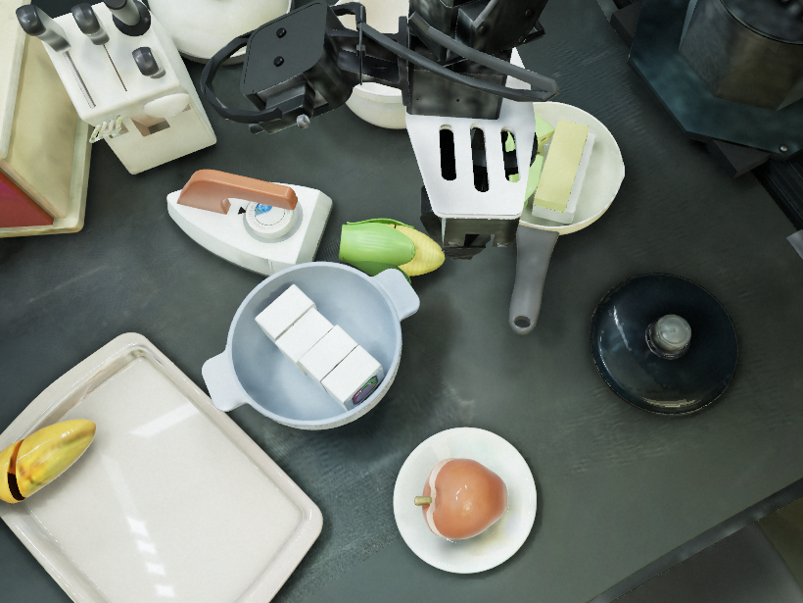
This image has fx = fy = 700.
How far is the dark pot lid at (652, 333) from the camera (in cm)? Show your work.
Physical size ≈ 11.4 cm
Edge pixels: (609, 290), (717, 398)
Size in pixels = √((717 - 609)² + (398 - 290)²) = 153 px
Distance = focal length · physical size / size in pixels = 700 · 11.4 / 153 = 52.2 cm
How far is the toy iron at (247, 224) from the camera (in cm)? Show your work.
Physical size ≈ 12.1 cm
Edge pixels: (168, 209), (321, 238)
Size in pixels = √((321 - 168)² + (238 - 209)²) = 156 px
Distance = focal length · physical size / size in pixels = 700 · 12.1 / 156 = 54.3 cm
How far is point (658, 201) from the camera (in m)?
0.581
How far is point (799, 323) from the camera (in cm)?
54.8
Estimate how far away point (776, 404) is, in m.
0.526
